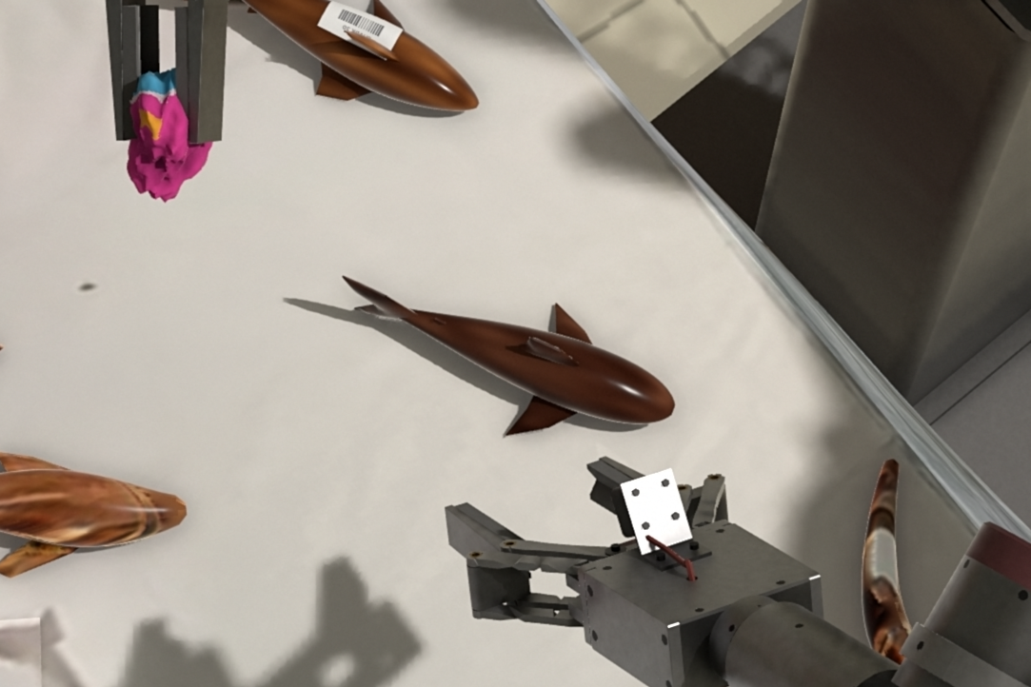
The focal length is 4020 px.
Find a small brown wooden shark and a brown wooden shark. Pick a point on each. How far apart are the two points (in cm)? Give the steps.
Small brown wooden shark: at (9, 498), depth ~ 214.2 cm
Brown wooden shark: at (376, 41), depth ~ 221.4 cm
Gap in the image plane ~ 31.7 cm
Depth gap = 221.4 - 214.2 = 7.2 cm
Distance = sqrt(gap in the image plane**2 + depth gap**2) = sqrt(31.7**2 + 7.2**2) = 32.5 cm
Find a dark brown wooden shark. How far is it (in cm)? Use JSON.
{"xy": [566, 363], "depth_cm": 216.1}
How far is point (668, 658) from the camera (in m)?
1.79
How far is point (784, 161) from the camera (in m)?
2.65
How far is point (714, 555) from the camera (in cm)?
184.3
